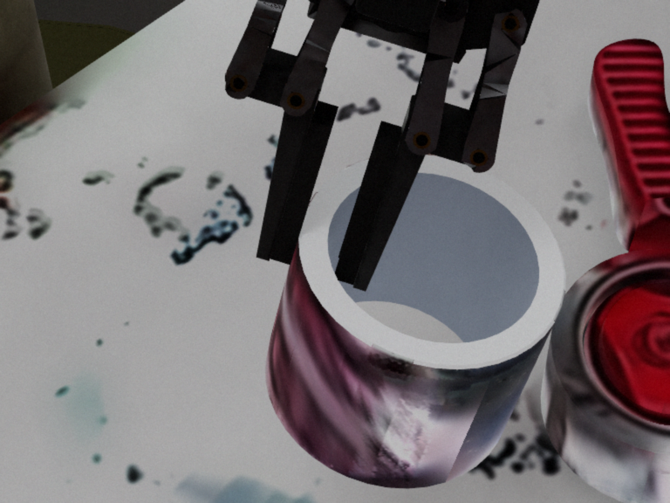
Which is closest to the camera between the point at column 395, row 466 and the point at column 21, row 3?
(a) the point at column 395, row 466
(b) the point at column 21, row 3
a
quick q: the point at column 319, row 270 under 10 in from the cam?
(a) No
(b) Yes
a
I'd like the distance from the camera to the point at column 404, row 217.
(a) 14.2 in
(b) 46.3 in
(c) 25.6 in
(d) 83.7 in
c
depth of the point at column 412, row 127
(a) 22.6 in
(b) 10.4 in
a
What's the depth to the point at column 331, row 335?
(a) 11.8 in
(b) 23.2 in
b
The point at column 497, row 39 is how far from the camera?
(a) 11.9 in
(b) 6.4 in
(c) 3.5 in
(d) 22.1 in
d
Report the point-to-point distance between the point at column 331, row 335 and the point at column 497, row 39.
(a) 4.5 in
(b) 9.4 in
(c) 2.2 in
a
